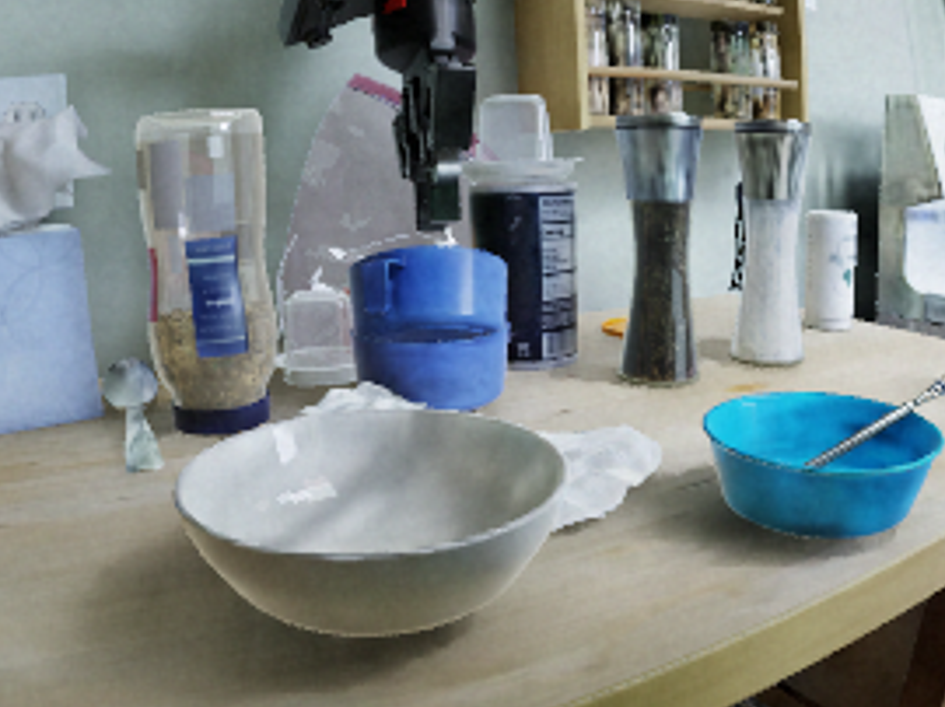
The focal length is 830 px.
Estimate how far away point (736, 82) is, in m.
0.784
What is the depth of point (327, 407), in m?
0.478
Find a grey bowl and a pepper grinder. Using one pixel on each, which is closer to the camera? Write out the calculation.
Grey bowl: at (362, 519), depth ≈ 34.5 cm
Pepper grinder: at (656, 180), depth ≈ 54.1 cm
Compare the depths: 34.5 < 54.1
Answer: grey bowl
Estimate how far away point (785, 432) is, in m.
0.398
